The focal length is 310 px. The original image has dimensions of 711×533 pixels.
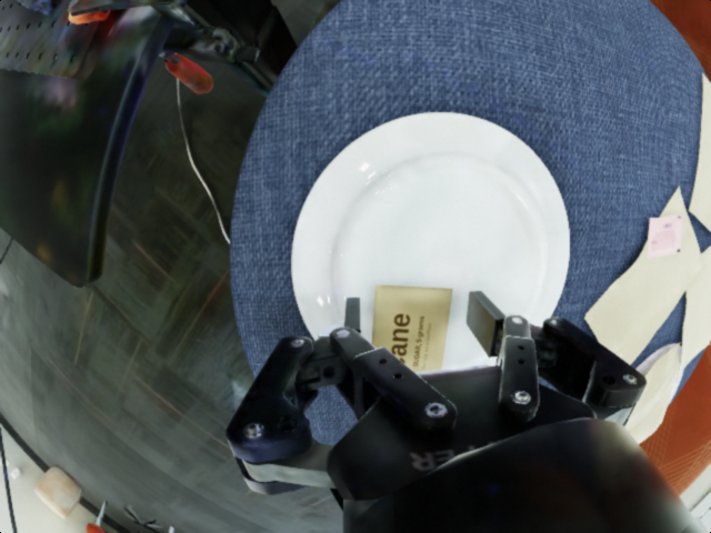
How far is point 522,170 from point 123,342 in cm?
146.1

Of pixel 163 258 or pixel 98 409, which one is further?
pixel 98 409

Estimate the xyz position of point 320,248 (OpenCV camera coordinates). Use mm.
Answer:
(-20, -11, 176)

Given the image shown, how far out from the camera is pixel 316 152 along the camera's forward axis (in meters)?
0.167

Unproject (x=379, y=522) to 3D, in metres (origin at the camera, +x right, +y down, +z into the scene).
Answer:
(0.004, 0.045, 0.040)

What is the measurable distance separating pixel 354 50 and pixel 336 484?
20.0 cm

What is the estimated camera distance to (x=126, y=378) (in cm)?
109.2

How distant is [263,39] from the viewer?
0.368 metres

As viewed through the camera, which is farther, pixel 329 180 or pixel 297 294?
pixel 297 294

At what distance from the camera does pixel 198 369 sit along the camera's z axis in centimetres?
105.2

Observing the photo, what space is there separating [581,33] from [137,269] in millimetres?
1277

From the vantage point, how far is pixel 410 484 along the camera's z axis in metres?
0.042

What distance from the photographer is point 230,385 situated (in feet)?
3.509

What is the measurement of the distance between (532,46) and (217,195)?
90.9 cm

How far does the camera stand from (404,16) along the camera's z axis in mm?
140

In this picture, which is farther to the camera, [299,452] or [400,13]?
[400,13]

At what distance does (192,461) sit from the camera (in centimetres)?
124.4
